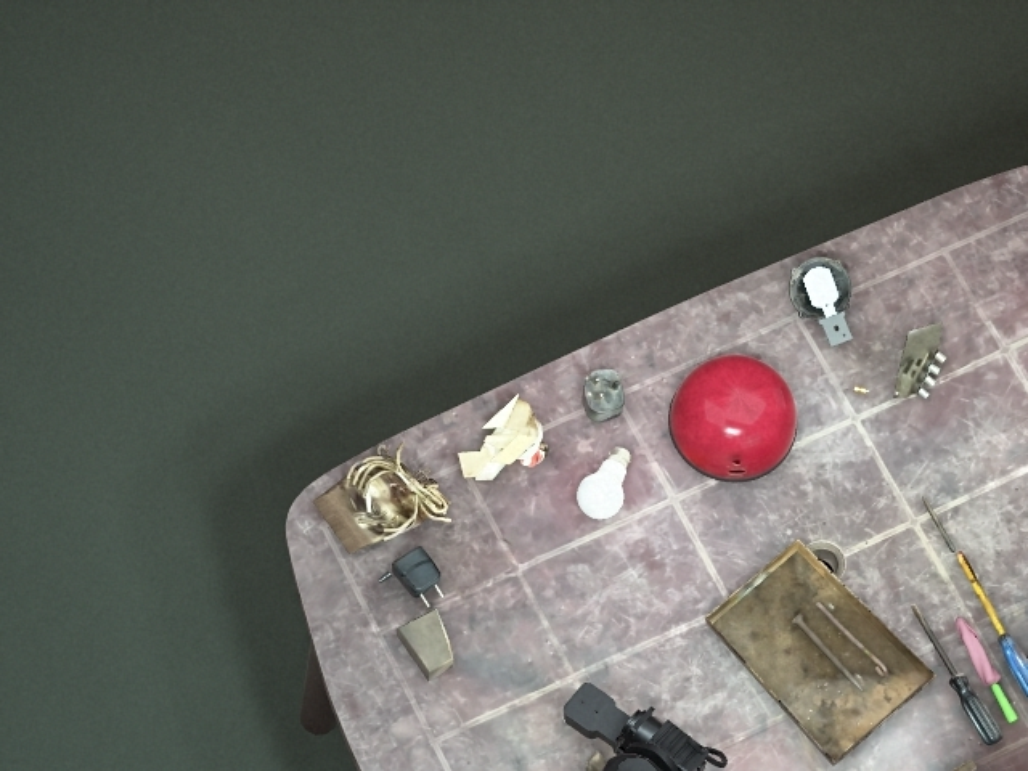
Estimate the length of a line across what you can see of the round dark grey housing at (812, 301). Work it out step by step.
True size ≈ 7.3 cm
Edge pixels: (792, 302), (849, 301)
Apparent size = sqrt((849 - 792)^2 + (302 - 301)^2) = 57 px
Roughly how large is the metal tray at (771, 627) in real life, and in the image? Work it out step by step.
True size ≈ 23.8 cm
Edge pixels: (754, 575), (885, 721)
Apparent size = sqrt((885 - 754)^2 + (721 - 575)^2) = 196 px
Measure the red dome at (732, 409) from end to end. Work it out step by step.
True size ≈ 15.8 cm
Edge pixels: (732, 355), (732, 483)
Apparent size = 483 - 355 = 128 px
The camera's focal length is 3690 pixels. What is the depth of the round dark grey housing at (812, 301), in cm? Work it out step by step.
Depth = focal length * true size / apparent size = 3690 * 7.3 / 57 = 472.6 cm
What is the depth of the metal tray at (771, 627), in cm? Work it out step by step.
Depth = focal length * true size / apparent size = 3690 * 23.8 / 196 = 448.1 cm
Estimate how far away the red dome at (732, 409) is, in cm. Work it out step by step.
Depth = focal length * true size / apparent size = 3690 * 15.8 / 128 = 455.5 cm
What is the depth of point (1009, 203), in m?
4.724
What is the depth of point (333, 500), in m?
4.497
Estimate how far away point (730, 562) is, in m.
4.510
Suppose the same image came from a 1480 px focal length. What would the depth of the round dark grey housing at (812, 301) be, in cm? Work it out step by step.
Depth = focal length * true size / apparent size = 1480 * 7.3 / 57 = 189.5 cm
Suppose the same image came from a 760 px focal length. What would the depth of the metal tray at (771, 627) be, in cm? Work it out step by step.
Depth = focal length * true size / apparent size = 760 * 23.8 / 196 = 92.3 cm
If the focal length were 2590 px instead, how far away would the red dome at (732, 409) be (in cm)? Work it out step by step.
Depth = focal length * true size / apparent size = 2590 * 15.8 / 128 = 319.7 cm
